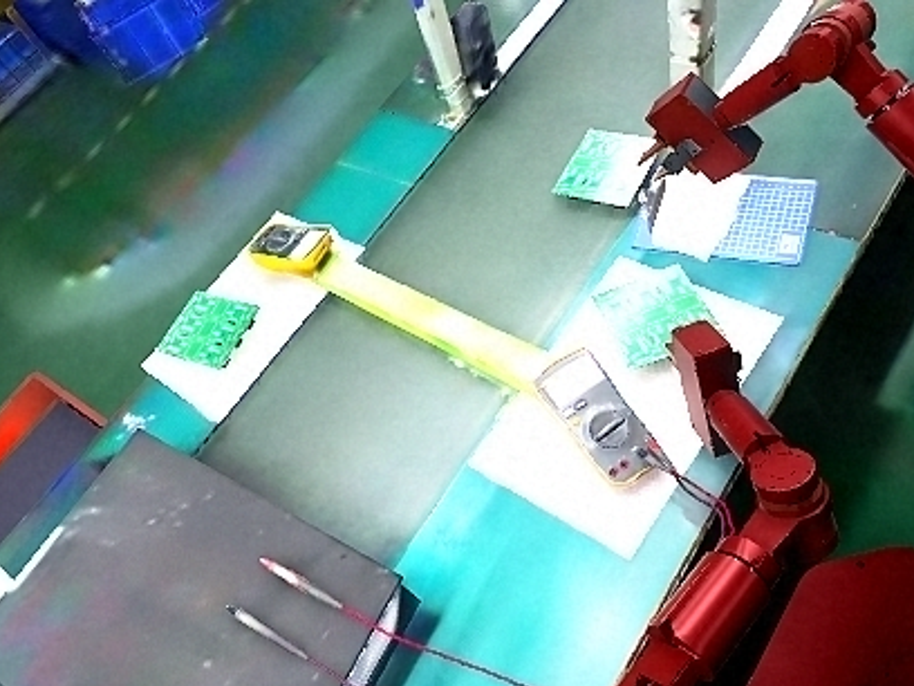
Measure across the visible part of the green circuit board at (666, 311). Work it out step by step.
True size ≈ 13.2 cm
Opposite edges: (611, 333), (703, 298)
Apparent size = √((703 - 611)² + (333 - 298)²) = 98 px
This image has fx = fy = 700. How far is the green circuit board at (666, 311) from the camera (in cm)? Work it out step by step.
Distance from the camera = focal length · true size / apparent size = 700 · 13.2 / 98 = 94.3 cm
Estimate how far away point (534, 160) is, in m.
1.239
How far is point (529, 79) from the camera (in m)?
1.351
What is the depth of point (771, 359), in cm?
92.5
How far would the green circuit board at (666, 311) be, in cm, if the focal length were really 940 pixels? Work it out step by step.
Distance from the camera = focal length · true size / apparent size = 940 · 13.2 / 98 = 126.6 cm
